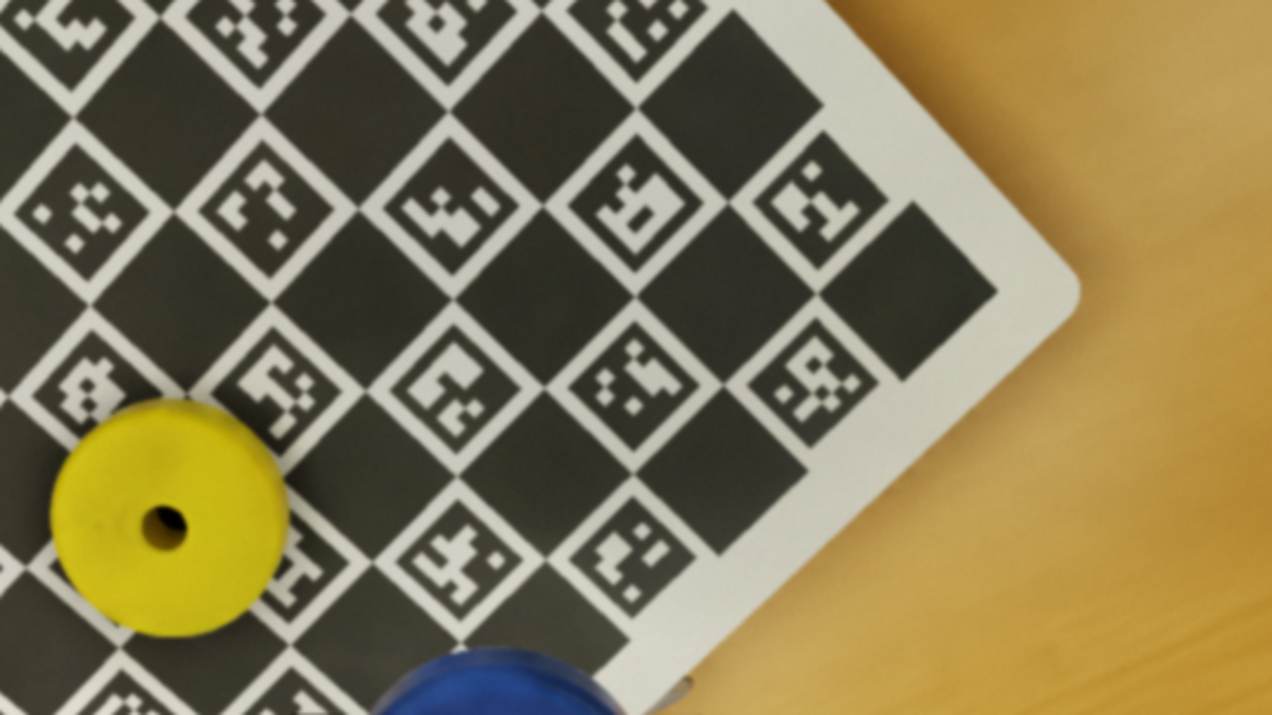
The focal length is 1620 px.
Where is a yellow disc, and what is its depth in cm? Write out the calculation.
Pixel: (124, 522)
Opposite edges: (87, 434), (254, 601)
Apparent size = √((254 - 87)² + (601 - 434)²) = 236 px
Physical size ≈ 3.6 cm
Depth = focal length · physical size / apparent size = 1620 · 3.6 / 236 = 24.7 cm
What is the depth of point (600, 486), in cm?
26.2
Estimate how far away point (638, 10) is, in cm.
24.1
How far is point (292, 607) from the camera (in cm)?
26.7
